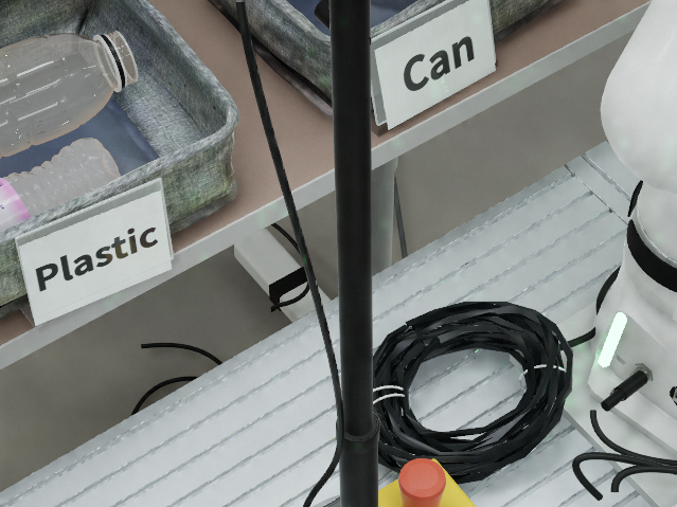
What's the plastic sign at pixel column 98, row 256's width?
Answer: I'd put it at 0.4 ft.
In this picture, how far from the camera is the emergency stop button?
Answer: It's about 4.2 ft away.
